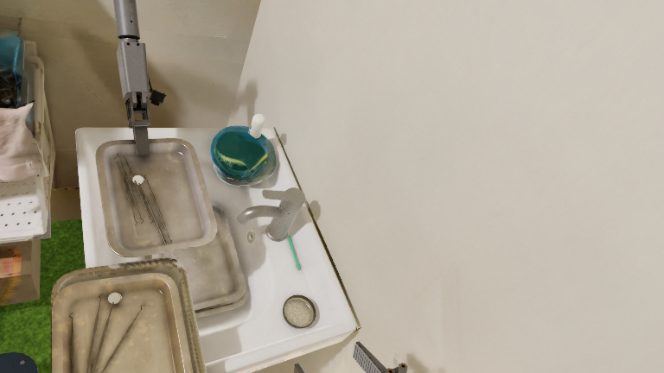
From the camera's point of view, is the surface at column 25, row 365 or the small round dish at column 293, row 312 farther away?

surface at column 25, row 365

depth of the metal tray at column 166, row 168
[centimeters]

80.6

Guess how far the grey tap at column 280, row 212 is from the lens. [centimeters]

89.1

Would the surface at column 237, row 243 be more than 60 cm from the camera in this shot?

Yes.

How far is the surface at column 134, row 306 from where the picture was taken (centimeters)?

67.3

